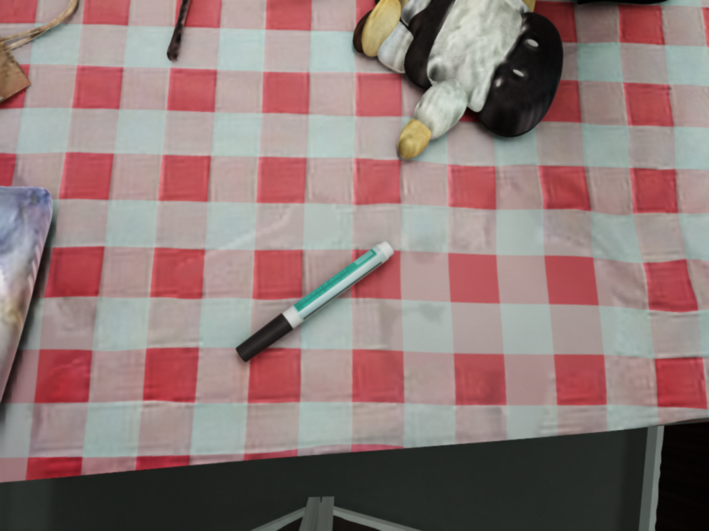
**The teal marker seen at (352, 276) is how far from the black marker cap seen at (247, 348)?**
97 mm

**From this vantage point, how far off is the brown paper bag seen at (19, 81)?**
474 mm

**Under 900 mm from the camera, pixel (58, 22)? Return a boolean.**
true

**Could you check which is nearer to the camera, the black marker cap seen at (247, 348) or the dark spoon seen at (171, 51)?**
the black marker cap

**Estimate, in the real 3D scene, the distance from the brown paper bag seen at (19, 81) to pixel (58, 22).**
63 mm

**What's the range from the camera to pixel (57, 272)?**
442 mm

